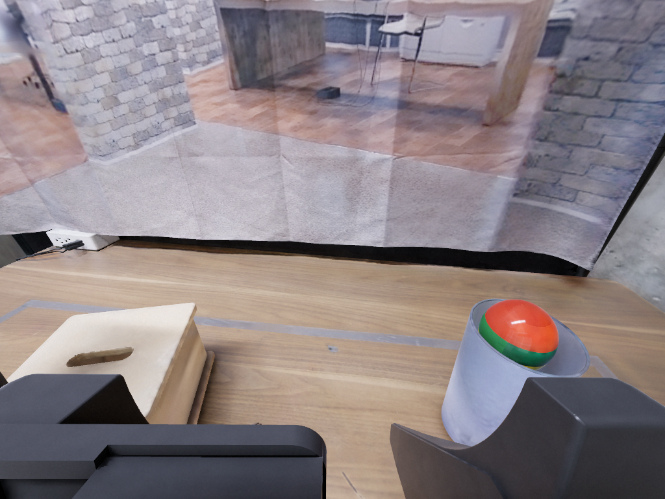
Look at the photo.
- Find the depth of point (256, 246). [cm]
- 70.2 centimetres
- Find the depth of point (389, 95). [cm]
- 42.7 centimetres
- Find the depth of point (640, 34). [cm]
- 36.3 centimetres
